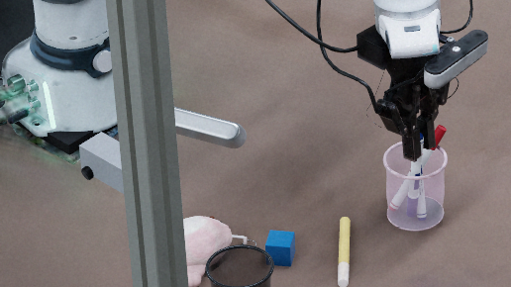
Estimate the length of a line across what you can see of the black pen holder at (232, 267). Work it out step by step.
Real size ~ 8.0 cm
Opposite edges: (209, 282), (271, 282)
Apparent size = 271 - 209 = 62 px
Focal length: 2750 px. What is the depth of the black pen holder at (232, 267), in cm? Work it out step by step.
Distance from the camera = focal length * real size / apparent size = 2750 * 8.0 / 62 = 354.8 cm
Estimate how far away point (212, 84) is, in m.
4.112
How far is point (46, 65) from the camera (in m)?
3.945
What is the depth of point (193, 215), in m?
3.852
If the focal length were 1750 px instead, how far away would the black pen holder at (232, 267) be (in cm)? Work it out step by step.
Distance from the camera = focal length * real size / apparent size = 1750 * 8.0 / 62 = 225.8 cm
